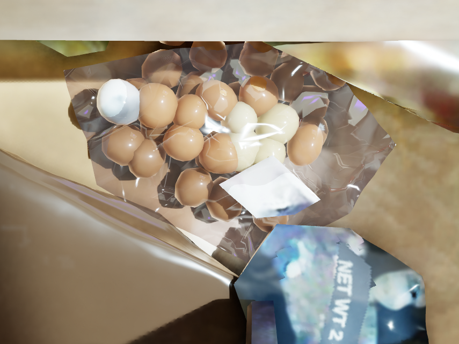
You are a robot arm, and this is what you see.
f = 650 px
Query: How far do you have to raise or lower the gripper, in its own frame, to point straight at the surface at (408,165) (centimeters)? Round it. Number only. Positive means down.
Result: -4
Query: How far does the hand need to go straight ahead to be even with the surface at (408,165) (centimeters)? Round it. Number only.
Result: 4
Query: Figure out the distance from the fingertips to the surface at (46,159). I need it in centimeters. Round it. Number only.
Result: 10
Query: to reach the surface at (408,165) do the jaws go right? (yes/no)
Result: Yes
